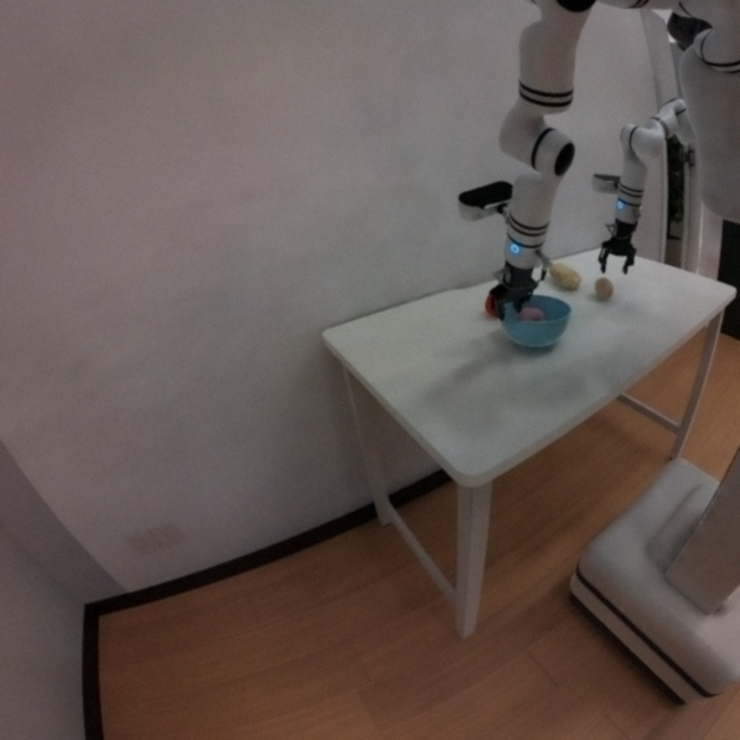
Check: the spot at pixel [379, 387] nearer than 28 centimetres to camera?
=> No.
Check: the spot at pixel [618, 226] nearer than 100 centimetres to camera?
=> Yes.
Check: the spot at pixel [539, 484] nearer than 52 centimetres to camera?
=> No.
